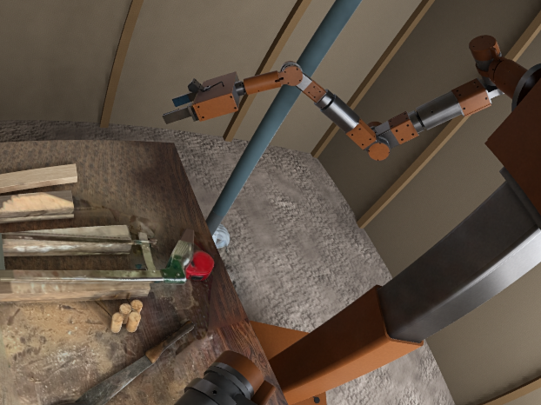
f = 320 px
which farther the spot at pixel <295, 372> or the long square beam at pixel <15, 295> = The spot at pixel <295, 372>.
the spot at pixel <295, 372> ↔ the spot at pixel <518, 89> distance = 87.1 centimeters.
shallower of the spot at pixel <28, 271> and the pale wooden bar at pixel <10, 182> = The spot at pixel <28, 271>.
